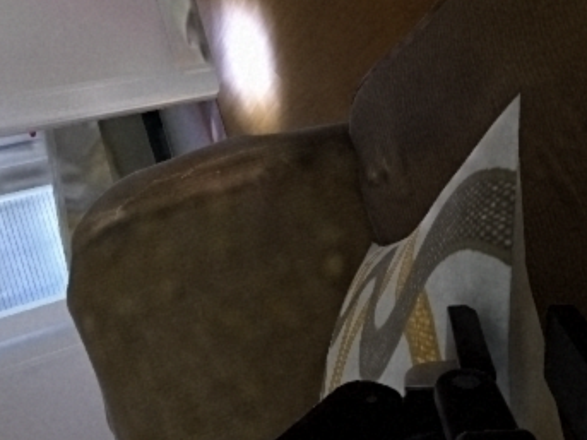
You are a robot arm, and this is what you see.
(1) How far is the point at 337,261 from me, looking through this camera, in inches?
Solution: Estimated at 23.6in.
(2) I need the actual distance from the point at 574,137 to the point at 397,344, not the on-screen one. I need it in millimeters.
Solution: 205mm
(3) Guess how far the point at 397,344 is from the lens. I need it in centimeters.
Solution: Roughly 20.8cm.
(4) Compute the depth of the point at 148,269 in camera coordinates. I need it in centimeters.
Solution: 57.7cm.
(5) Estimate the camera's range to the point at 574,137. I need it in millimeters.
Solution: Maybe 344mm.
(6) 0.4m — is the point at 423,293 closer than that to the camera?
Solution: yes
